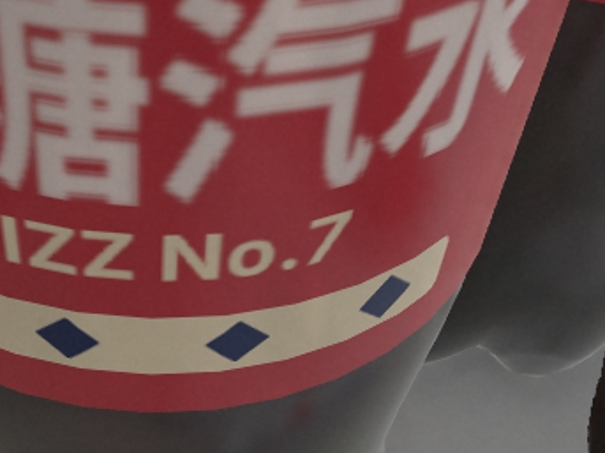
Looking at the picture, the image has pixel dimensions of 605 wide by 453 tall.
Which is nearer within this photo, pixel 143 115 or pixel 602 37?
pixel 143 115

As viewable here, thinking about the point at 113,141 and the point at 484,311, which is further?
the point at 484,311

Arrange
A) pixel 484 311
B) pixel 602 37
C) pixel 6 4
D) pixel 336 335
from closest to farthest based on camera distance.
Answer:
pixel 6 4, pixel 336 335, pixel 602 37, pixel 484 311

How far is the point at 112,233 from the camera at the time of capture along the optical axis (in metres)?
0.083

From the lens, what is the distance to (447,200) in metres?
0.097

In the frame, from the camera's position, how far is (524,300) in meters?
0.215

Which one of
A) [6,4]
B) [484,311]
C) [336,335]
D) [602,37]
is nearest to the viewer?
[6,4]

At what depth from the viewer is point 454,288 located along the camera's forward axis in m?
0.117

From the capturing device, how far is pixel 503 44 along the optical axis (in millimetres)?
86

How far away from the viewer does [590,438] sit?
11.6 cm

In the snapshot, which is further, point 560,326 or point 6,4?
point 560,326

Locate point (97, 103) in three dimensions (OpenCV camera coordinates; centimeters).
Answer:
(-1.5, -0.9, 7.3)

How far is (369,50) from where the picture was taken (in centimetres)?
7.6

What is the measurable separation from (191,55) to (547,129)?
0.123 metres

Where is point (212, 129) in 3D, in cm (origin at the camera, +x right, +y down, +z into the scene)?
(-0.7, -0.7, 7.6)

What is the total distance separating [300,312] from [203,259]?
13 millimetres

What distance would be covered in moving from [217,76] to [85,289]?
2.6cm

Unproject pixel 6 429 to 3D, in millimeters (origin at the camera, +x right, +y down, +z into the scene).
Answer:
(-32, 22, 110)

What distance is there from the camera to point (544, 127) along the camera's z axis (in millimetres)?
183

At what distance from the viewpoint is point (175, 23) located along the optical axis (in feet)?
0.226

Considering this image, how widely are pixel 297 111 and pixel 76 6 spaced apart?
1.9cm

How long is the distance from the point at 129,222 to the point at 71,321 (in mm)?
15

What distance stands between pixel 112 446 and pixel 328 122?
0.048m
